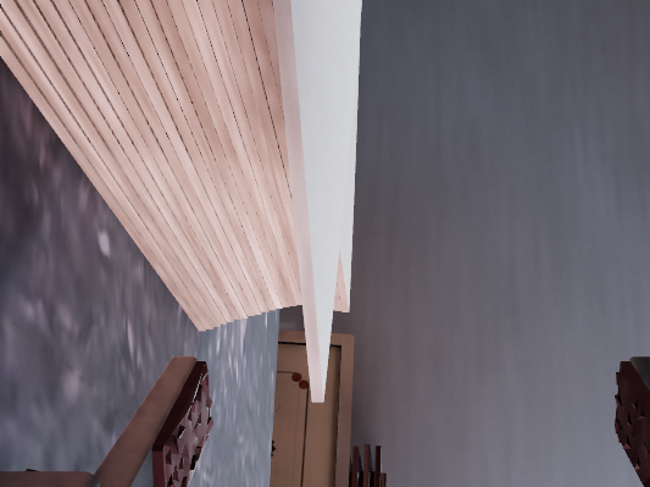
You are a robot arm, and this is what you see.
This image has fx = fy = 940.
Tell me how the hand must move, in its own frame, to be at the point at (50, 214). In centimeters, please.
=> Left by 10.5cm, up by 2.1cm, forward by 8.2cm
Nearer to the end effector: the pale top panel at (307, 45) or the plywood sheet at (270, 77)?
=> The pale top panel
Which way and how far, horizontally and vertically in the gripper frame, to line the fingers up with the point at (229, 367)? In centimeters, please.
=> Left by 10.3cm, down by 13.9cm
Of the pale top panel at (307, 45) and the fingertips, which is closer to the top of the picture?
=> The pale top panel at (307, 45)
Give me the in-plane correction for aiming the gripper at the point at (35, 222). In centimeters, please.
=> Left by 10.5cm, up by 2.1cm
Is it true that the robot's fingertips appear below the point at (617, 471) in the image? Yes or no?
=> No
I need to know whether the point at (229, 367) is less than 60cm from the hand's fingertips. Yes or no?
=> Yes
